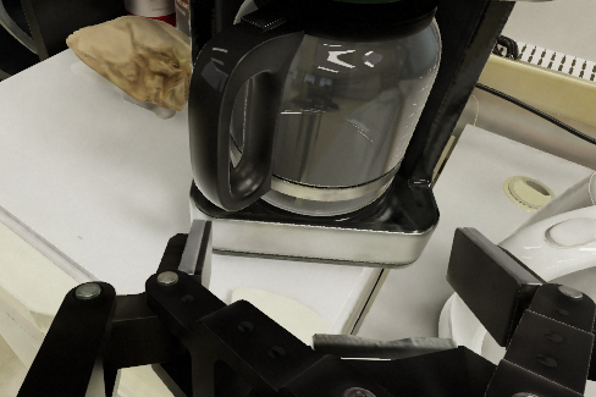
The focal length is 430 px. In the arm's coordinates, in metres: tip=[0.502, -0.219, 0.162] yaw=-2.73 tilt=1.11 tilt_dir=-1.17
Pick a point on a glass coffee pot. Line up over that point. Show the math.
Glass coffee pot: at (324, 106)
Spot straight below the gripper: (282, 384)
Gap right in the image ~ 0.015 m
Gap up in the image ~ 0.107 m
Image right, in the arm's axes = (cos(yaw), sin(yaw)) = (cos(-2.73), sin(-2.73)) = (-0.916, -0.400)
Image up, in the arm's axes = (-sin(yaw), cos(yaw)) = (0.400, -0.916)
Move = gap right * image right + gap up * image up = 0.015 * (-0.916, -0.400) + 0.107 * (0.400, -0.916) = (0.029, -0.104) m
New position = tip + move = (0.502, -0.219) + (0.029, -0.104) = (0.531, -0.323) m
Distance to move = sqrt(0.029**2 + (-0.104)**2) = 0.108 m
Already lined up (within 0.02 m)? 0.108 >= 0.02, so no
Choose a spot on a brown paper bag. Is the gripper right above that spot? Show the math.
Brown paper bag: at (158, 71)
Spot straight below the gripper: (282, 384)
Gap right in the image ~ -0.130 m
Gap up in the image ~ 0.310 m
Image right, in the arm's axes = (cos(yaw), sin(yaw)) = (cos(-2.73), sin(-2.73)) = (-0.916, -0.400)
Image up, in the arm's axes = (-sin(yaw), cos(yaw)) = (0.400, -0.916)
Move = gap right * image right + gap up * image up = -0.130 * (-0.916, -0.400) + 0.310 * (0.400, -0.916) = (0.243, -0.232) m
New position = tip + move = (0.502, -0.219) + (0.243, -0.232) = (0.745, -0.451) m
Distance to move = sqrt(0.243**2 + (-0.232)**2) = 0.336 m
Lined up (within 0.02 m)? 0.336 >= 0.02, so no
